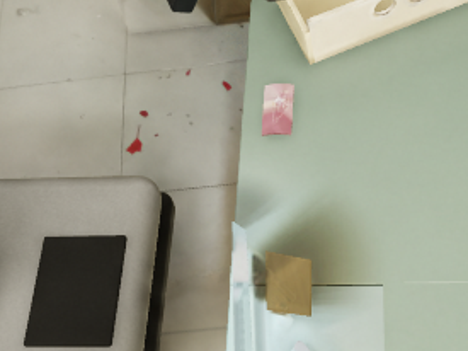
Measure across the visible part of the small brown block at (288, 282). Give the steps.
Physical span ≈ 5.8 cm
Edges: (288, 255), (288, 313)
Span in pixels = 313 - 255 = 58 px
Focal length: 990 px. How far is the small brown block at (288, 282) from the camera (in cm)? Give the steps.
Distance from the camera = focal length · physical span / span in pixels = 990 · 5.8 / 58 = 99.0 cm
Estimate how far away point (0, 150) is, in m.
2.094
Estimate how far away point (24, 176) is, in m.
2.050
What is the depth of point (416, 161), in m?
1.014
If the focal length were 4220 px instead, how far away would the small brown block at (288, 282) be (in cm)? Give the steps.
Distance from the camera = focal length · physical span / span in pixels = 4220 · 5.8 / 58 = 422.0 cm
